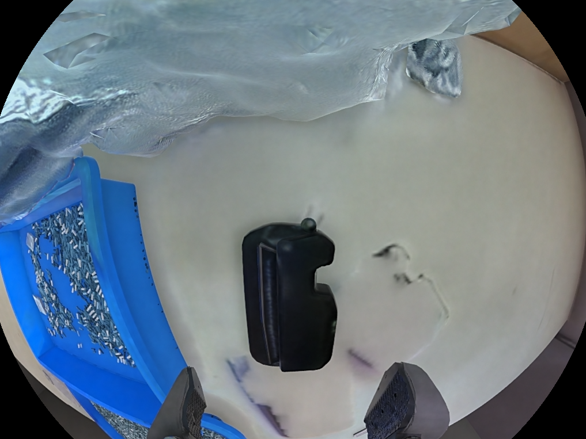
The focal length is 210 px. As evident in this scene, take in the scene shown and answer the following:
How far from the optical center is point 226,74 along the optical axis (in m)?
0.06

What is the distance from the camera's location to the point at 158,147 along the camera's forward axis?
0.403ft

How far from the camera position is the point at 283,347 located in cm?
12.6

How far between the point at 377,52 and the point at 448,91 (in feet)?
0.41

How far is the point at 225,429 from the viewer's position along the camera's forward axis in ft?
0.43

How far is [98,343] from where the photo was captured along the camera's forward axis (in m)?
0.15

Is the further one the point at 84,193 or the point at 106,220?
the point at 106,220

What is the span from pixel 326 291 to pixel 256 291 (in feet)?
0.15

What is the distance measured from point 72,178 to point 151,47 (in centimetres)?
10.7

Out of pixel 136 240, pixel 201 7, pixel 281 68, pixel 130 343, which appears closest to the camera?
pixel 201 7

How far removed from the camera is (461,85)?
12.3 centimetres

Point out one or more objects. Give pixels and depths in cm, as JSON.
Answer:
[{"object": "black holder", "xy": [307, 308], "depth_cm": 12.4}]

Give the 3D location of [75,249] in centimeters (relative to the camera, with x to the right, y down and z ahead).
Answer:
(-22.6, 3.1, 13.8)

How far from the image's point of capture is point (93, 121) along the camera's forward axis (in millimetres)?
60

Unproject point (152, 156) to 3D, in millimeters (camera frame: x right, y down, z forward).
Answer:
(-107, -48, 133)

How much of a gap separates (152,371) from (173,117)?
0.16 meters

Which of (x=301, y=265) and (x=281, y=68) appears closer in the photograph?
(x=281, y=68)

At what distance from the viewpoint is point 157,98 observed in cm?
7.3
